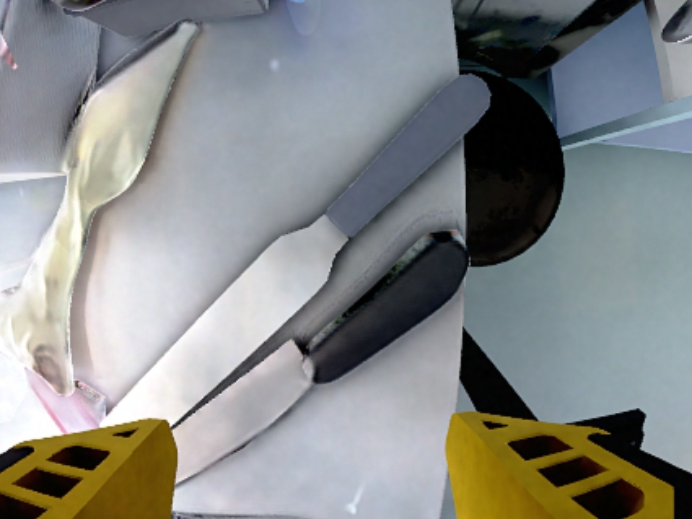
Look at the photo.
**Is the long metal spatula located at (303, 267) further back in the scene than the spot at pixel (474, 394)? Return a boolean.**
false

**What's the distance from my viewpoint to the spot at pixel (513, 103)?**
about 488 mm

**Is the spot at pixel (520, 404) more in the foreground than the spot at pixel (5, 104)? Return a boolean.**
false

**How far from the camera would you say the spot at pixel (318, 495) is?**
about 264 mm

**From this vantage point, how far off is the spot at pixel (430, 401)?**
about 250 mm

